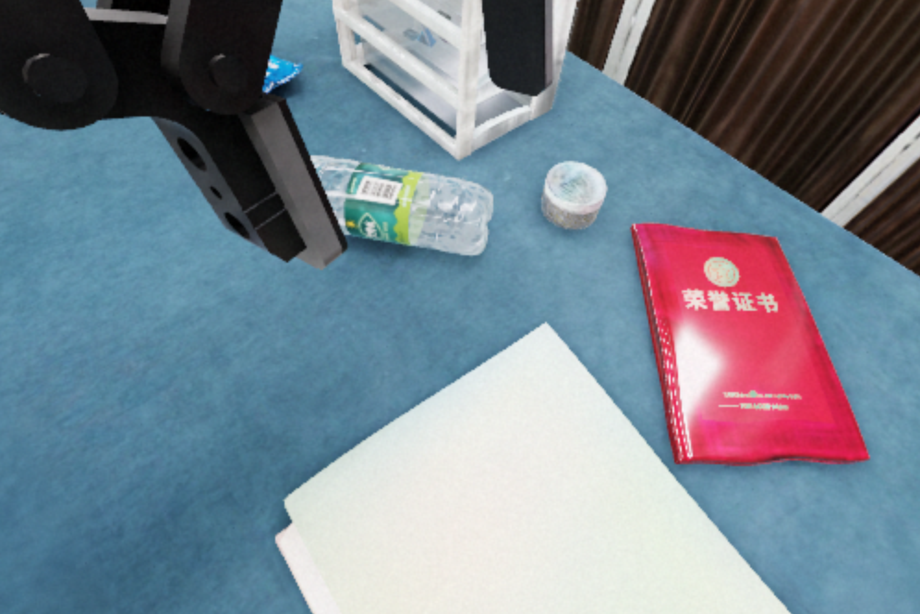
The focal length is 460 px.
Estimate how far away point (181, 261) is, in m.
0.380
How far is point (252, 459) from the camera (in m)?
0.304
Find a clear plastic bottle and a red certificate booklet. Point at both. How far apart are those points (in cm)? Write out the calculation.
Clear plastic bottle: at (436, 200), depth: about 38.0 cm
Red certificate booklet: at (712, 361), depth: about 38.1 cm
Gap across the image: about 26.2 cm
Depth gap = 38.1 - 38.0 = 0.1 cm
Total distance = sqrt(gap across the image^2 + depth gap^2) = sqrt(26.2^2 + 0.1^2) = 26.2 cm
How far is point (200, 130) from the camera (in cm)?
7.2
